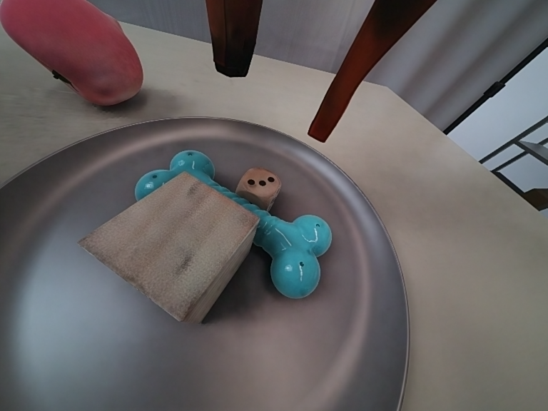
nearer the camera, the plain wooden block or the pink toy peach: The plain wooden block.
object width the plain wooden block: 5.7 centimetres.
